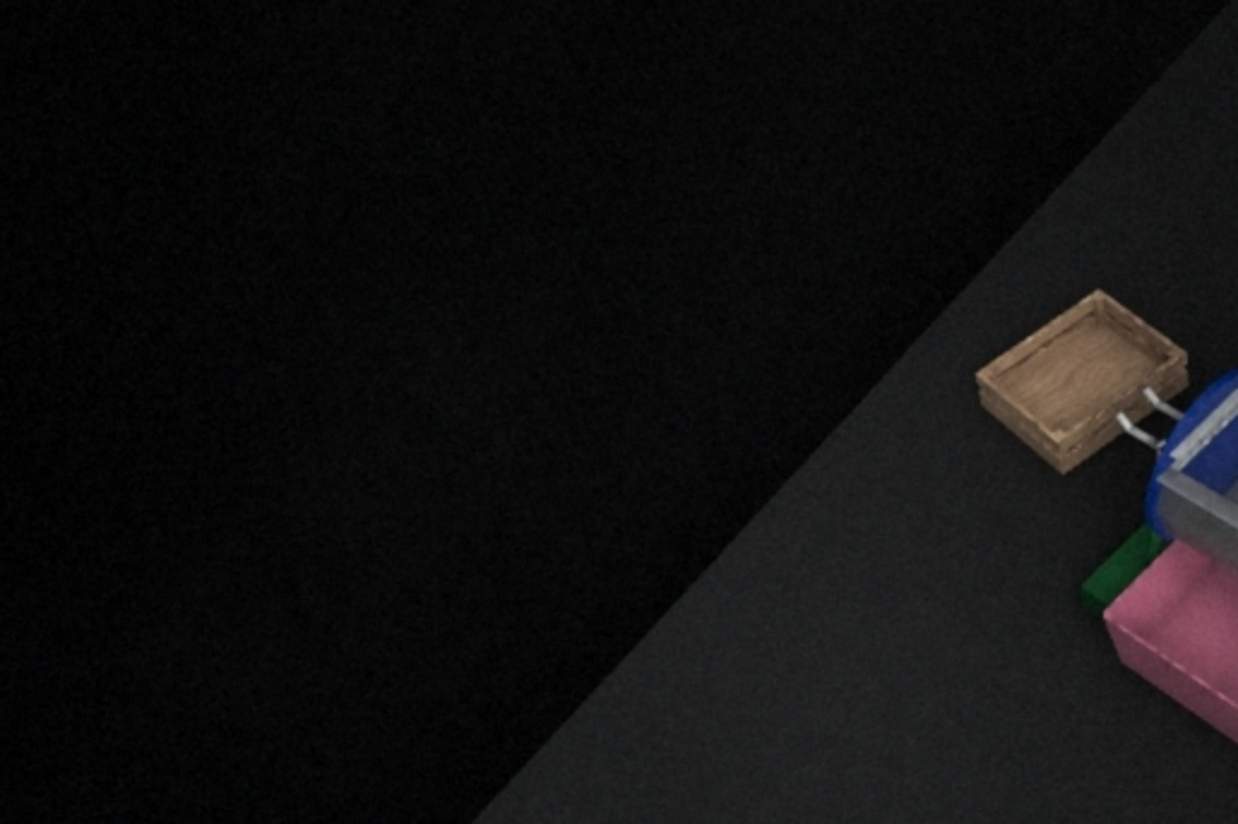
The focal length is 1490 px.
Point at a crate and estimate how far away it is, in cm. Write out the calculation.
Pixel: (1061, 416)
Endpoints: (1011, 429), (1153, 328)
Apparent size = sqrt((1153 - 1011)^2 + (429 - 328)^2) = 174 px
Real size ≈ 11.9 cm
Depth = focal length * real size / apparent size = 1490 * 11.9 / 174 = 101.9 cm
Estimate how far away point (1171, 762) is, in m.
0.85
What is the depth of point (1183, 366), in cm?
100.7
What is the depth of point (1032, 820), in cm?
85.3
